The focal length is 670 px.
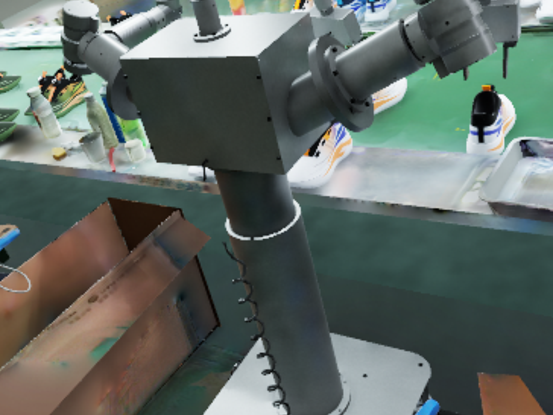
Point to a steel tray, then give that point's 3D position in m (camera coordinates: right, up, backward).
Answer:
(524, 186), at (0.521, 0.044, -1.435)

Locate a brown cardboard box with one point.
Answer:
(129, 315)

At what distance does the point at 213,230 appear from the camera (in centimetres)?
295.1

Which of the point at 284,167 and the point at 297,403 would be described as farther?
the point at 297,403

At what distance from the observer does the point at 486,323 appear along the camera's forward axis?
2.149 metres

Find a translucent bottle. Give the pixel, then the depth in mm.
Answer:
[110,142], 2054 mm

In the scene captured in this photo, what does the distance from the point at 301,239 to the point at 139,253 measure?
81.0 centimetres

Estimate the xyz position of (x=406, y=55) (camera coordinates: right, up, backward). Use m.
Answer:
(0.192, 0.225, -1.009)

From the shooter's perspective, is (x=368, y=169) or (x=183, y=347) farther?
(x=183, y=347)

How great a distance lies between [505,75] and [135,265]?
1.139 meters

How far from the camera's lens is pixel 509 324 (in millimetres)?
2124

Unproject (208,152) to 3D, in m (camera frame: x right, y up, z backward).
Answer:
(-0.122, 0.098, -1.198)

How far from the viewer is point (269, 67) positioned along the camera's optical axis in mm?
1058

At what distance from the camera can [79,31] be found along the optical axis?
136.5 cm

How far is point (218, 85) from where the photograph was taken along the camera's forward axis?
109.6 centimetres

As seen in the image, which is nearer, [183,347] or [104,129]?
[104,129]

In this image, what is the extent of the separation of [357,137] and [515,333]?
31.63 inches

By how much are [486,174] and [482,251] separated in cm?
100.4

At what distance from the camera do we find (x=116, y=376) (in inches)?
79.28

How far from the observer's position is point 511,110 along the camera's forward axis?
173.3cm
